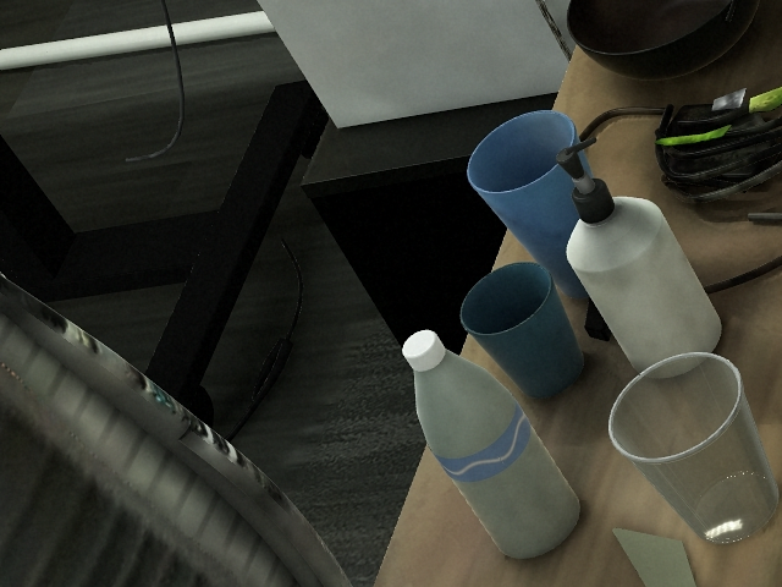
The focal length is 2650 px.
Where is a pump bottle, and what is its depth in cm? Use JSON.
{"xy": [634, 287], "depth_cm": 186.7}
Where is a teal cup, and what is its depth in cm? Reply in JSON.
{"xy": [512, 324], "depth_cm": 199.3}
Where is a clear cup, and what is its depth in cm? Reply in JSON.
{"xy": [692, 445], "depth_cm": 180.7}
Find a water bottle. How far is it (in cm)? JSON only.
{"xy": [530, 514], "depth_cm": 183.2}
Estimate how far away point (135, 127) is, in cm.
399.2
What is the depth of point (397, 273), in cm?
281.6
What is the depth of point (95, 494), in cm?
182.6
